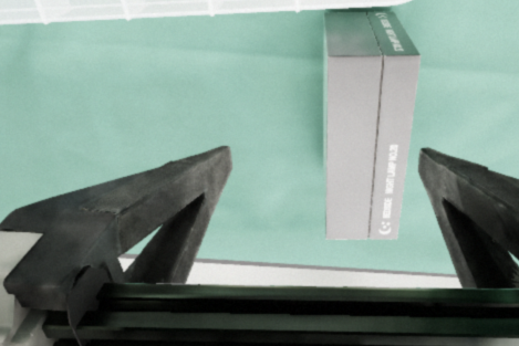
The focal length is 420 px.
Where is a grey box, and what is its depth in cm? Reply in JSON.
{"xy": [354, 39], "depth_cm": 25.4}
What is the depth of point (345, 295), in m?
0.086
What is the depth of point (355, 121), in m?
0.253
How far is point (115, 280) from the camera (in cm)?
9.5
